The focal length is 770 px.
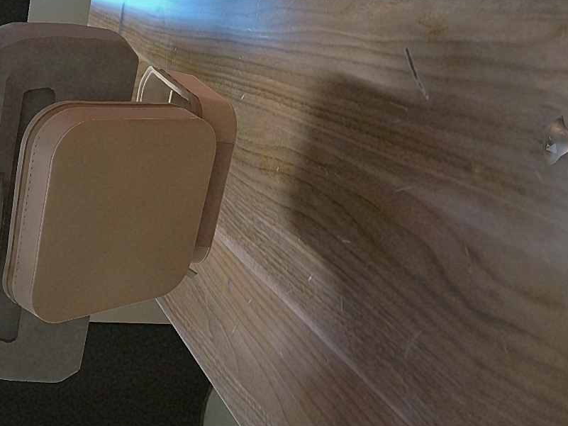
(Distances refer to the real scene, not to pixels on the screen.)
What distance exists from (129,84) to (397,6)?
0.505 ft

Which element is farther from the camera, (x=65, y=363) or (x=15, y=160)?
(x=65, y=363)

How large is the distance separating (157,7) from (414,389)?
23.24 inches

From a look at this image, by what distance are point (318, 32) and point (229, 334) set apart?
0.238 m

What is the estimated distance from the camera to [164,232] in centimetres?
38.3

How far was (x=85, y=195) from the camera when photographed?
13.15 inches

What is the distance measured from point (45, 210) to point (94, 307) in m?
0.065

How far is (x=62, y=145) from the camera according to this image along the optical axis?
314 millimetres

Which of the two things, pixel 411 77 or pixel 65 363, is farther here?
pixel 65 363

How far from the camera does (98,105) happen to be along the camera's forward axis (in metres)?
0.344

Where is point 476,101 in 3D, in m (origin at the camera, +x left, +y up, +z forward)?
(-0.090, 0.052, 0.360)

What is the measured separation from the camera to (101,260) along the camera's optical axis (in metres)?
0.357

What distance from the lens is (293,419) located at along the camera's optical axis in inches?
19.25

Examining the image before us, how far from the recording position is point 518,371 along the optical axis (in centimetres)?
32.3

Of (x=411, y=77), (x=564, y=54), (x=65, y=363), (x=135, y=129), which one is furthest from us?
(x=65, y=363)

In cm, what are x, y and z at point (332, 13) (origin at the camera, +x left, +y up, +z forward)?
(-3.1, 12.7, 48.9)

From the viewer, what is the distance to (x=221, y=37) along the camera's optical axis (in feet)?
2.163

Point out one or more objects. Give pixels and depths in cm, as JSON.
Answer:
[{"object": "beige jewelry box", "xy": [103, 227], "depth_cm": 35.0}]
